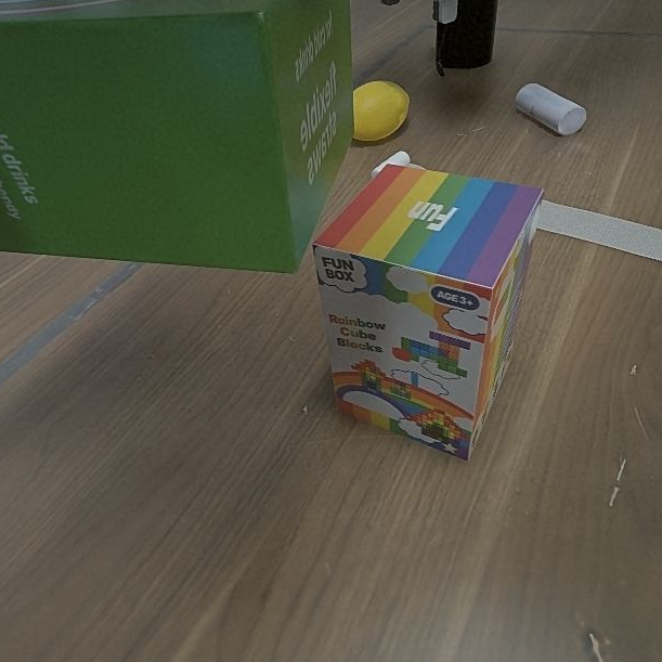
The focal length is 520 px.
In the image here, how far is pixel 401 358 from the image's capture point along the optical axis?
0.865 feet

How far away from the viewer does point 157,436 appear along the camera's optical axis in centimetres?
33.2

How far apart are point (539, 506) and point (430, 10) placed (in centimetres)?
98.0

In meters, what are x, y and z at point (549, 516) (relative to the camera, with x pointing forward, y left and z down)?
(0.269, -0.113, 0.096)

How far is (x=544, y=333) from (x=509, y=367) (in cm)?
4.2

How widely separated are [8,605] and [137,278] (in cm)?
26.4

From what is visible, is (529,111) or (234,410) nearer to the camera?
(234,410)

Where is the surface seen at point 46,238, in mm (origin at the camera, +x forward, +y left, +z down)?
(134, 73, -24)

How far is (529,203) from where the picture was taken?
0.808 feet

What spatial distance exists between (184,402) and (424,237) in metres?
0.202

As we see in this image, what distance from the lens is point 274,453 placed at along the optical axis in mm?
313

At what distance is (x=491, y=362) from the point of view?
0.860 ft

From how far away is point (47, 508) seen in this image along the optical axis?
0.303m

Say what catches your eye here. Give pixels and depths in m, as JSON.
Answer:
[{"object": "pale cylinder", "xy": [547, 113], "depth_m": 0.560}, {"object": "lemon", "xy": [375, 108], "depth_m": 0.556}, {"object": "toy box", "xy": [403, 257], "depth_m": 0.226}, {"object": "white bandage", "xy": [567, 218], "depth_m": 0.452}]

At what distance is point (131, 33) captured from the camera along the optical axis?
0.302 ft

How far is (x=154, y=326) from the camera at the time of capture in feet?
1.337

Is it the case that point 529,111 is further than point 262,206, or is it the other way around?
point 529,111

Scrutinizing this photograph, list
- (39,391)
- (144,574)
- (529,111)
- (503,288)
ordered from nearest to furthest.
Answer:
1. (503,288)
2. (144,574)
3. (39,391)
4. (529,111)
